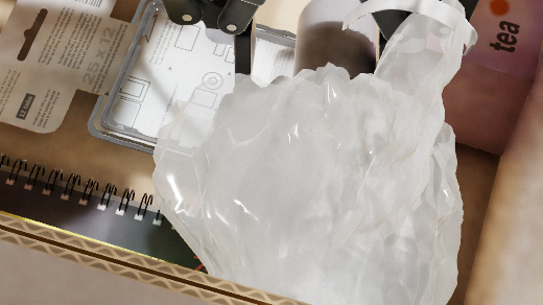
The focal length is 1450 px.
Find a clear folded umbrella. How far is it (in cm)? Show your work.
Location: (319, 150)
Edges: (157, 133), (456, 156)
Span in the image = √((456 - 157)² + (156 - 133)²) = 300 px
Physical span ≈ 12.0 cm
Depth = focal length · physical span / span in the image = 1450 · 12.0 / 300 = 58.0 cm
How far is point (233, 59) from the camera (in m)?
0.682
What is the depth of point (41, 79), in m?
0.666
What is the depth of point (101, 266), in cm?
34.2
